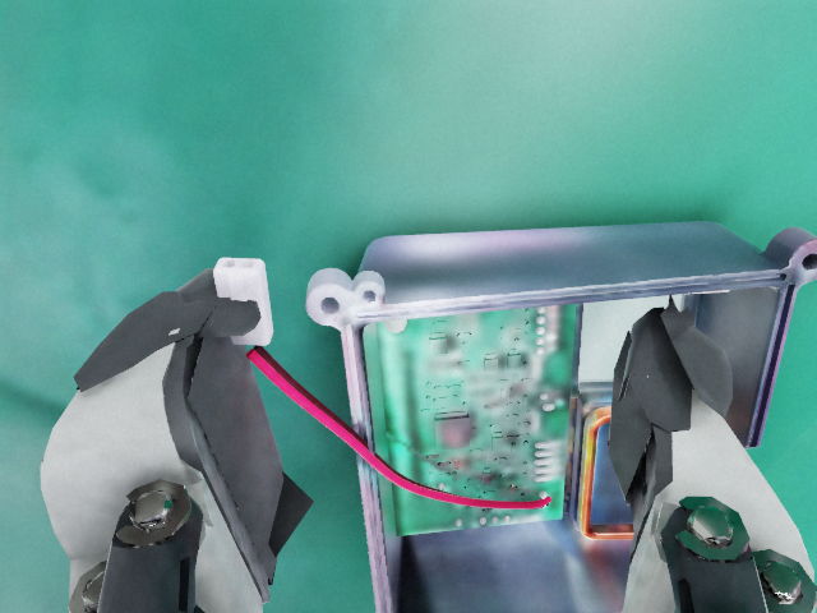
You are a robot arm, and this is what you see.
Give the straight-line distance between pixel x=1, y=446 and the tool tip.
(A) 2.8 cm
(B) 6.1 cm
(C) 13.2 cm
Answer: C
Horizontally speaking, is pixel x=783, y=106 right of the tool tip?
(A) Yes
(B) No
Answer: A
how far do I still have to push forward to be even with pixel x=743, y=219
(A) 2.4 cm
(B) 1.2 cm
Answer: A
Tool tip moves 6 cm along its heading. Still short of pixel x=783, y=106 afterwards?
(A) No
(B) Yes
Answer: A
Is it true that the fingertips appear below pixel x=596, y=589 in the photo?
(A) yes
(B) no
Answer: B
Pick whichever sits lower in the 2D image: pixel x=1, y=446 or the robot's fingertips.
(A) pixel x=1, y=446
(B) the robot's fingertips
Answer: A
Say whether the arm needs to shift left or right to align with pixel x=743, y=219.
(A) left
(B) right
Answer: B
